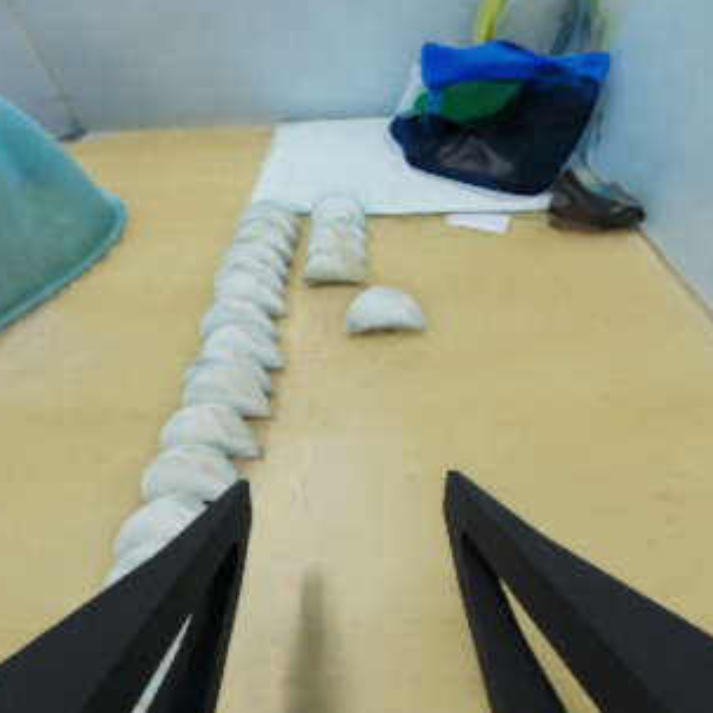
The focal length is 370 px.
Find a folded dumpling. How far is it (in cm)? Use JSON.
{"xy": [340, 264], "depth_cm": 23.5}
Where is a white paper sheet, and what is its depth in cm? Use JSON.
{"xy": [337, 142], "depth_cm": 36.7}
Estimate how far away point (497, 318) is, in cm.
22.0
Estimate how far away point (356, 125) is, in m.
0.391
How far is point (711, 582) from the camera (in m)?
0.136
